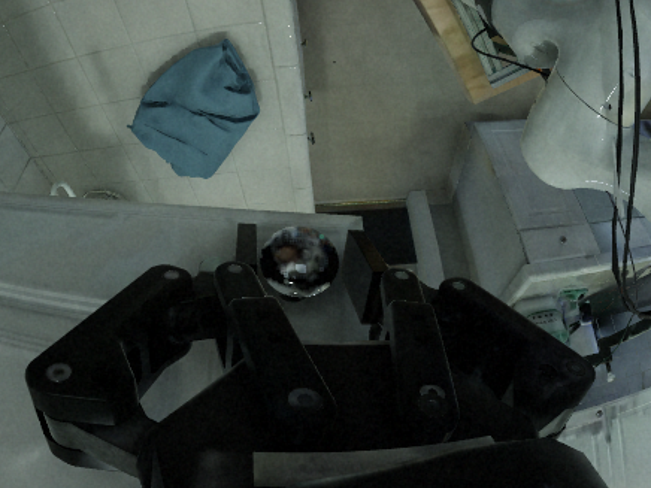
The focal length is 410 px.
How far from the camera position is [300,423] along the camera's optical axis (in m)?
0.065

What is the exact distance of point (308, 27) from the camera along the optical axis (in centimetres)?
145.4

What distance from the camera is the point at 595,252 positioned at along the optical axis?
138.8cm

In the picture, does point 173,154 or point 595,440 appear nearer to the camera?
point 173,154

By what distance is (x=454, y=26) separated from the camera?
0.675m

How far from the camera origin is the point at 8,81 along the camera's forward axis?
0.559 meters

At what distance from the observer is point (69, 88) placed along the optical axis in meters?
0.602

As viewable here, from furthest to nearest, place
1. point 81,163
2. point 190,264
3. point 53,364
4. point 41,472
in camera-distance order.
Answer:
point 81,163 > point 190,264 > point 41,472 > point 53,364

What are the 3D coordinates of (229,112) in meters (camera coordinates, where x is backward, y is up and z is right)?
(-0.626, 0.214, -0.154)

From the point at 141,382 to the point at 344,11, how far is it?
5.278 feet

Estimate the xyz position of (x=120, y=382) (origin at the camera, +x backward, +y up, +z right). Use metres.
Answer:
(-0.069, -0.028, -0.038)

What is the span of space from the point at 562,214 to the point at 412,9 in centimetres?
100.4

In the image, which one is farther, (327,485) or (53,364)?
(53,364)

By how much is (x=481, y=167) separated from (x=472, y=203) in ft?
0.731

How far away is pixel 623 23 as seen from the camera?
269mm

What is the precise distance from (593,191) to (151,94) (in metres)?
1.758

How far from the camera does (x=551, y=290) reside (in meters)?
1.452
